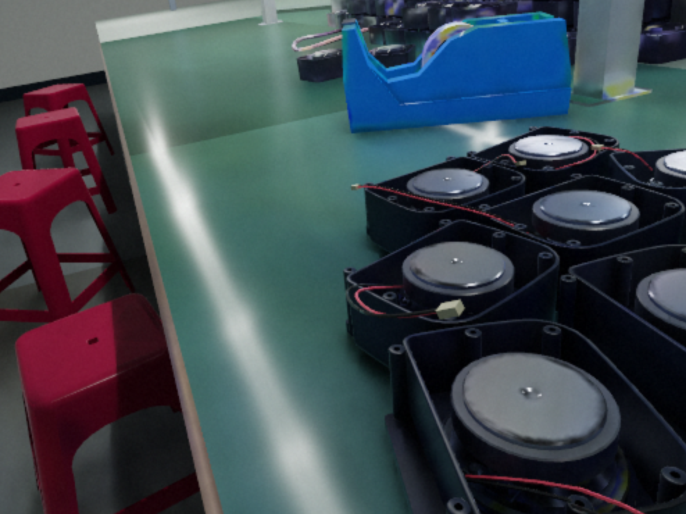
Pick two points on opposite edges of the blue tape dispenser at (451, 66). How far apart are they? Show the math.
True size ≈ 20.4 cm
Edge pixels: (343, 76), (569, 56)
Size in the image = √((569 − 343)² + (76 − 56)²) = 227 px
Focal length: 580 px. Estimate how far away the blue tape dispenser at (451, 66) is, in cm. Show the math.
Distance = focal length × true size ÷ size in the image = 580 × 20.4 ÷ 227 = 52.1 cm
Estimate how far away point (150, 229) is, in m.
0.422
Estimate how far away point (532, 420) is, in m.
0.159
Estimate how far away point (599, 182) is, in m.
0.310
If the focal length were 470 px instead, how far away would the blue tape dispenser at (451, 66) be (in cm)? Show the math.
Distance = focal length × true size ÷ size in the image = 470 × 20.4 ÷ 227 = 42.2 cm
